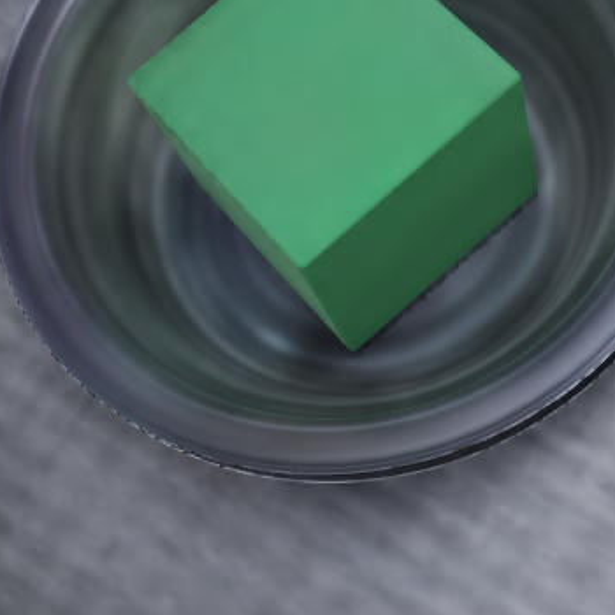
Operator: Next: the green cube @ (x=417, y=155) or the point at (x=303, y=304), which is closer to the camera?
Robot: The green cube @ (x=417, y=155)
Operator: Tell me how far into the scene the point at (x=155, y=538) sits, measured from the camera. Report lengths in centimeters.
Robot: Roughly 29.3 cm
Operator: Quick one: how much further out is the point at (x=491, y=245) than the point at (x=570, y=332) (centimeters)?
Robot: Roughly 5.3 cm
